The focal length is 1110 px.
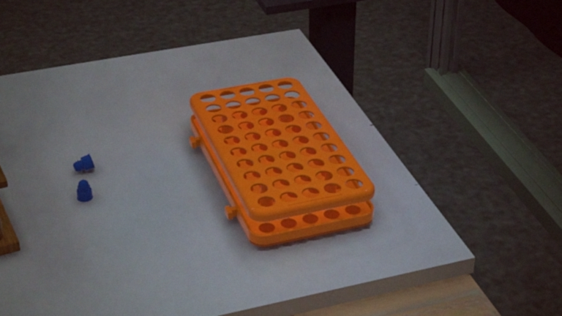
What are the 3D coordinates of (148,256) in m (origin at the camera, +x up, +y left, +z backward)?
(-0.093, 0.126, -1.052)

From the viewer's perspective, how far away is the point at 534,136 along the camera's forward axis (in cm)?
231.9

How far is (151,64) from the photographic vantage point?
1364mm

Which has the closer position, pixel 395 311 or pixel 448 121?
pixel 395 311

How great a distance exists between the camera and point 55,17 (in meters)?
2.780

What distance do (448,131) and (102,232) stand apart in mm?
1364

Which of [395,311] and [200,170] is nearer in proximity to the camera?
[395,311]

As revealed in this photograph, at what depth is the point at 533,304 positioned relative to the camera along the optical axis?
1.879 m

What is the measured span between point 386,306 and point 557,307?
93.5 cm

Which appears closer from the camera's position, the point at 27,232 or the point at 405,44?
the point at 27,232

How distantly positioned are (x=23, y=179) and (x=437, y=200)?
3.696 ft

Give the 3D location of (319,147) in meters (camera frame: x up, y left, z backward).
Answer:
(0.011, -0.039, -1.127)

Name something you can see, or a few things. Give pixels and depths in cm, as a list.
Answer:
- orange plastic test tube rack [271,164]: 110.1 cm

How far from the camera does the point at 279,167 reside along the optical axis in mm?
1097

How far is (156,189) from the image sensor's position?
114.2cm

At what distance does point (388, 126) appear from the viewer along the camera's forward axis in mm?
2350

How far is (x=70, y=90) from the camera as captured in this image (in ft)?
4.301

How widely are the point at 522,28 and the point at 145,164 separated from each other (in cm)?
174.5
